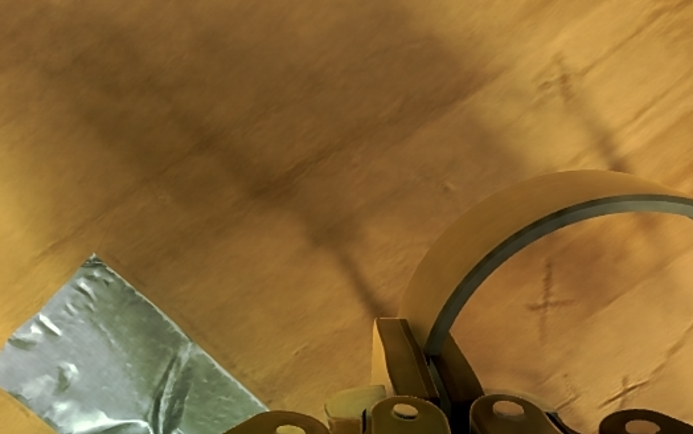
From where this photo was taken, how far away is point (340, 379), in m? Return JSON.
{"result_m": 0.241}
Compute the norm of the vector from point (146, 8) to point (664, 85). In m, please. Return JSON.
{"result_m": 0.146}
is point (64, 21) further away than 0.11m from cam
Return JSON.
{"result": true}
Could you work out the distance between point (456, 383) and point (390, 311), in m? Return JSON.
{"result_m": 0.096}
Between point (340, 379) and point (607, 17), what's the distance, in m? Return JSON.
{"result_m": 0.127}
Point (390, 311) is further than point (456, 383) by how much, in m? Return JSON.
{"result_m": 0.096}
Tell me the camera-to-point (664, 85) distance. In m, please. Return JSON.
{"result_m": 0.235}
